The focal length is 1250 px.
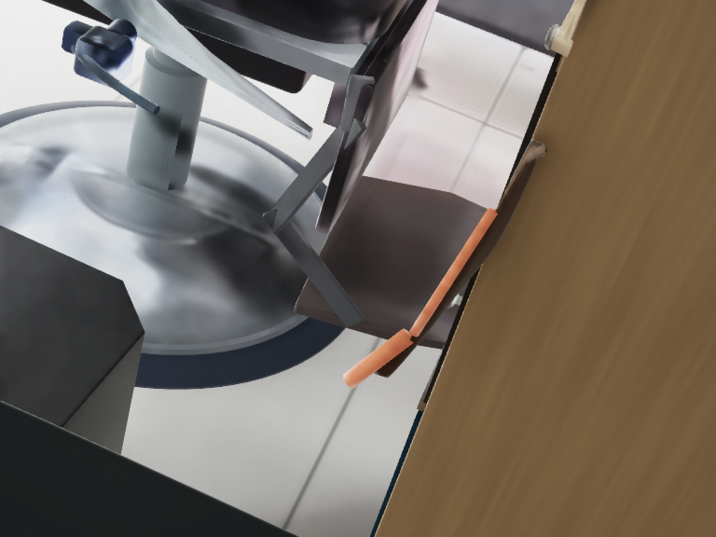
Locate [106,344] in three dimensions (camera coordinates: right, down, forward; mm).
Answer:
(-271, 82, 1348)

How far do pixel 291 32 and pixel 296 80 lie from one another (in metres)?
0.081

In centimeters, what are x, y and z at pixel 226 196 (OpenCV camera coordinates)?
(-19.8, -10.8, 187.6)

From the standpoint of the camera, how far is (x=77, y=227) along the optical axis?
175.4 cm

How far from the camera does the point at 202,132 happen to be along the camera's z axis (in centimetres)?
202.9

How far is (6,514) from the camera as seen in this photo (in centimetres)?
46.3

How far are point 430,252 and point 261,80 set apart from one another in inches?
16.89

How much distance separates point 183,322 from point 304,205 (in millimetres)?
355

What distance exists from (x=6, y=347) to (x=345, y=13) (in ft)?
1.715

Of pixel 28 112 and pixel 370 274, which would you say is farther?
pixel 28 112

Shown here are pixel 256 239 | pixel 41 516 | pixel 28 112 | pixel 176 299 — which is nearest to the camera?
pixel 41 516

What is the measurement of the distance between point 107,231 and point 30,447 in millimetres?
1292

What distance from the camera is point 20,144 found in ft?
6.243

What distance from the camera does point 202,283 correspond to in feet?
5.749

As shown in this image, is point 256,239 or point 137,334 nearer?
point 137,334

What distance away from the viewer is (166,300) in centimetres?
172.0

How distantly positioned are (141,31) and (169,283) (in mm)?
435

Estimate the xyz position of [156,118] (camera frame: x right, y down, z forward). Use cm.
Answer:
(-28.4, -21.1, 176.0)

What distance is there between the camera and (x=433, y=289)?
1741 millimetres

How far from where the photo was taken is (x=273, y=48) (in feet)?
4.664

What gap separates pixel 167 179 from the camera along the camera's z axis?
1.824 m

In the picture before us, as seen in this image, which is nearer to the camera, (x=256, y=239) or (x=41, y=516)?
(x=41, y=516)

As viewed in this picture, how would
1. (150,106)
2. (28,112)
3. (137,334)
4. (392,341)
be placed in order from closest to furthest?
(392,341) → (150,106) → (137,334) → (28,112)
